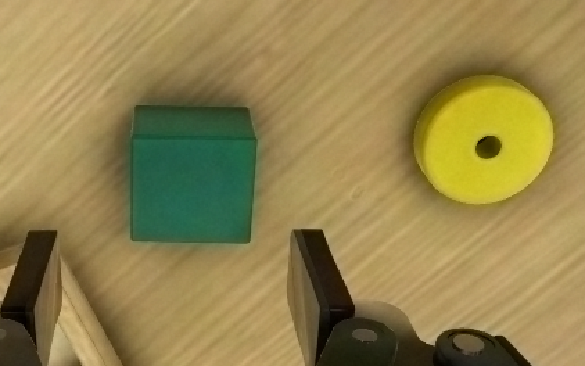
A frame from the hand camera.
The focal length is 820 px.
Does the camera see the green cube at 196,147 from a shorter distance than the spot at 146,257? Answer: Yes.
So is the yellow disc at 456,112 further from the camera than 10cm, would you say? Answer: Yes.
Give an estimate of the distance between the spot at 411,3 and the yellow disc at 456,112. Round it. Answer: 3cm.
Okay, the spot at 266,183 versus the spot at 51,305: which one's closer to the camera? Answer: The spot at 51,305.
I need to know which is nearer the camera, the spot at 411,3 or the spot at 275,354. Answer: The spot at 411,3.
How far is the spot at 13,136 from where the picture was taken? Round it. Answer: 23cm.
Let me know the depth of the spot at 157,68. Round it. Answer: 23cm.
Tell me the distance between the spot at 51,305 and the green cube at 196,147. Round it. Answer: 6cm.
